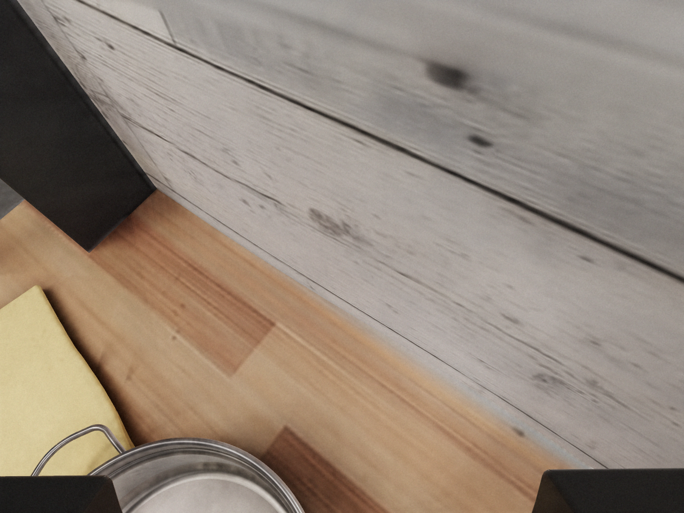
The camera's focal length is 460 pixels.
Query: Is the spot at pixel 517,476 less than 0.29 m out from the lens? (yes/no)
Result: yes
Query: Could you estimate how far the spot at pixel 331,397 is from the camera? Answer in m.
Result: 0.183 m
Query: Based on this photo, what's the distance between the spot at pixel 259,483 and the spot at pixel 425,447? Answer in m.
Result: 0.062 m
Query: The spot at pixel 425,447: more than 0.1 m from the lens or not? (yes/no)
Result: yes
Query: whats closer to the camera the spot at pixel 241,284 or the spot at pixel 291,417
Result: the spot at pixel 291,417
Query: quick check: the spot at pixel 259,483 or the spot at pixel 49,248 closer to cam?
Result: the spot at pixel 259,483
